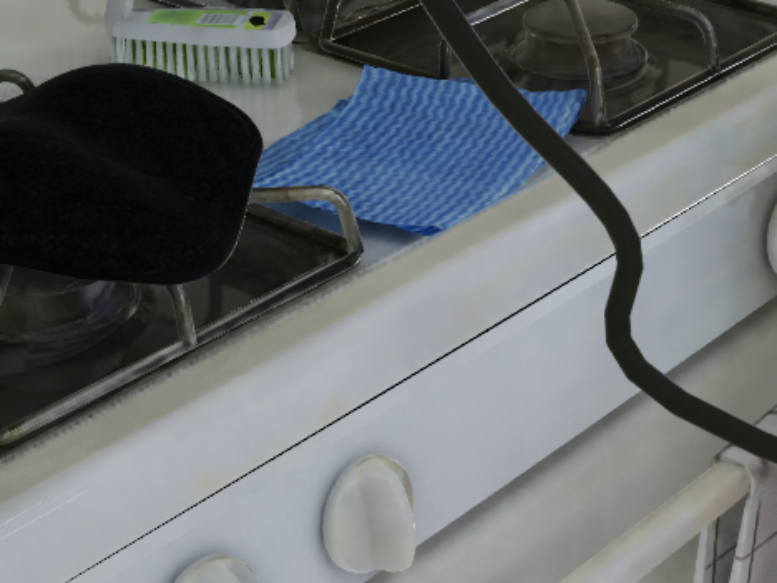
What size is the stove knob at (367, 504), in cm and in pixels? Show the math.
True size ~ 5.0 cm
Edge pixels: (365, 455), (370, 571)
Size in pixels = sqrt((370 - 365)**2 + (571 - 455)**2) = 116 px
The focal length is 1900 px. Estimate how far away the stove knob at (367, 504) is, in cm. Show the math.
Distance = focal length * true size / size in pixels = 1900 * 5.0 / 116 = 81.9 cm
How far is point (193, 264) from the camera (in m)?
0.779
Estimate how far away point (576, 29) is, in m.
1.030
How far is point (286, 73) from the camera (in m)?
1.060
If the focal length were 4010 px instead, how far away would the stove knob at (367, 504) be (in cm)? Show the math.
Distance = focal length * true size / size in pixels = 4010 * 5.0 / 116 = 172.8 cm
